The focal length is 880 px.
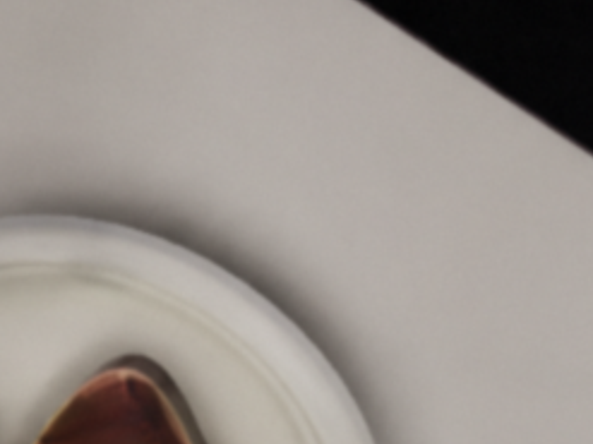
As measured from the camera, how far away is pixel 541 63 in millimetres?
928

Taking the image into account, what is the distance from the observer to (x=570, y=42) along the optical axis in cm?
92.1

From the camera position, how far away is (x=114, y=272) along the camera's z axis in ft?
0.653

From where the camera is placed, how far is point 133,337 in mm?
219

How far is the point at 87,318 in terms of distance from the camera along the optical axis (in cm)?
21.8

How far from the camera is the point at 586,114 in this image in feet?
3.076

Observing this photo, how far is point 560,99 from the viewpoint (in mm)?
936
